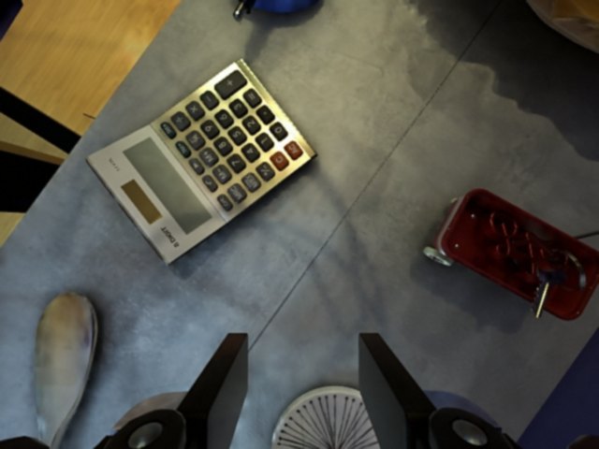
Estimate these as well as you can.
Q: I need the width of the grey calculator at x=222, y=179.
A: 10.0 cm.
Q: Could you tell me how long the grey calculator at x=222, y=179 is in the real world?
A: 14.1 cm.
